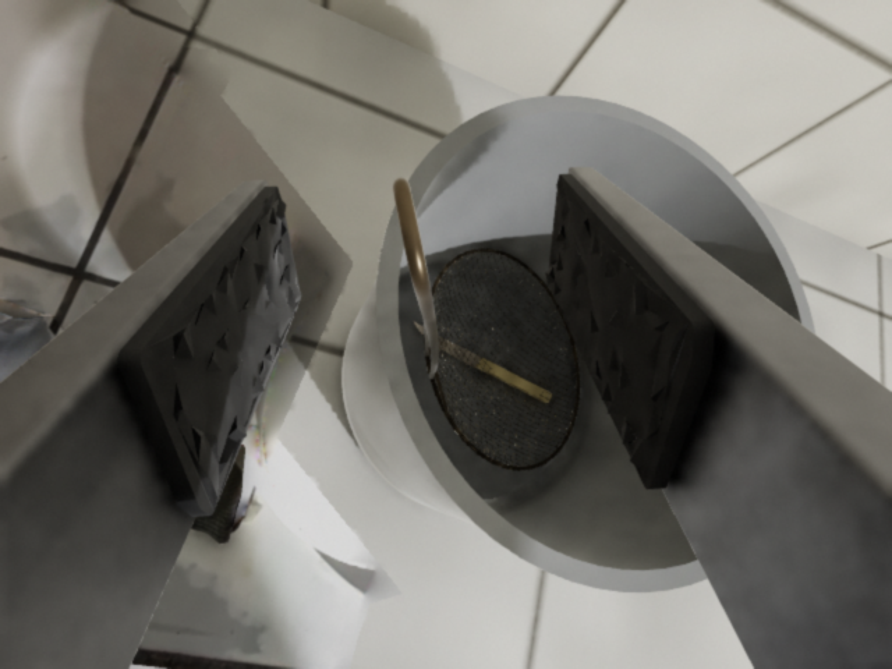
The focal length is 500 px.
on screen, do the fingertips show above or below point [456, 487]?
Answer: above
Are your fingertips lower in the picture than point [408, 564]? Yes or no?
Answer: no
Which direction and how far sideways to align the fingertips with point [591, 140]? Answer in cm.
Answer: right: 13.0 centimeters
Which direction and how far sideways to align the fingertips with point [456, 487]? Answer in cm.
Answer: right: 1.4 centimeters
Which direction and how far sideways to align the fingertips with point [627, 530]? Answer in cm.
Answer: right: 15.2 centimeters
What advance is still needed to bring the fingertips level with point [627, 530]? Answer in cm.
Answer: approx. 14.6 centimeters
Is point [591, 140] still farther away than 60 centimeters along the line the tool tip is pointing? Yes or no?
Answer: no
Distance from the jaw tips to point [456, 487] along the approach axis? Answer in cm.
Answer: approx. 9.0 centimeters
